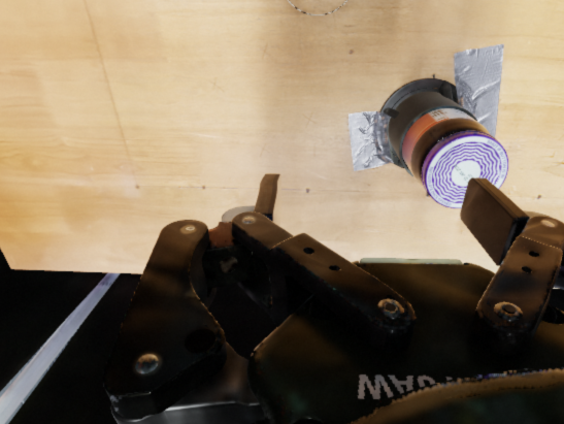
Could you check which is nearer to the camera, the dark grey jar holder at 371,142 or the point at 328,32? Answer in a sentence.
Depth-wise, of the dark grey jar holder at 371,142 and the point at 328,32, the nearer is the point at 328,32.
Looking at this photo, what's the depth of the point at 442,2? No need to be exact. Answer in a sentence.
From the lens, the point at 442,2 is about 31 centimeters away.
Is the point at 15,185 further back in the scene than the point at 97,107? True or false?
True.
